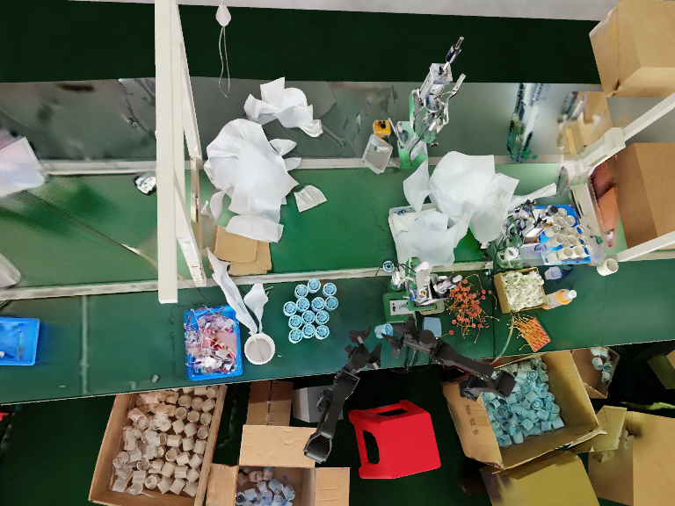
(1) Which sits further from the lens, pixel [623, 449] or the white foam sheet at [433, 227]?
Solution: Pixel [623, 449]
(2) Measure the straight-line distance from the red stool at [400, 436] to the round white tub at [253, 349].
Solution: 0.83 m
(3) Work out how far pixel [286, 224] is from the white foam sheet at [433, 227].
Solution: 0.66 m
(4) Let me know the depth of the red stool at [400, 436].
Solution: 2.45 m
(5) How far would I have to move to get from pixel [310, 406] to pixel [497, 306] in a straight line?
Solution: 0.96 m
